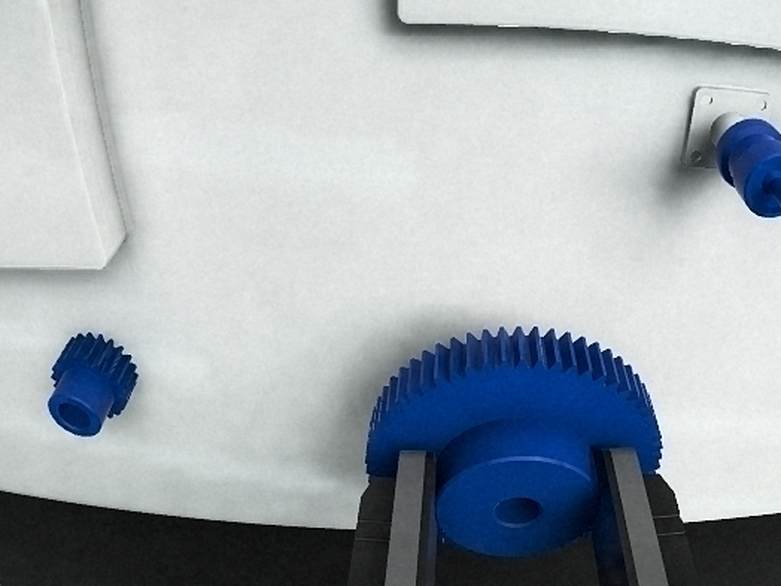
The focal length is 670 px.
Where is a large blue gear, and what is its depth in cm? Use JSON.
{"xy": [516, 443], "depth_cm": 12.1}
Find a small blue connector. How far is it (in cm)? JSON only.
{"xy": [763, 157], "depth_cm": 10.6}
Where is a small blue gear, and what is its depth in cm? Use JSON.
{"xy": [106, 386], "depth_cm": 15.4}
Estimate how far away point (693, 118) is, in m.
0.127
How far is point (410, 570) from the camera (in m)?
0.103
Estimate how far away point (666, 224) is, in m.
0.144
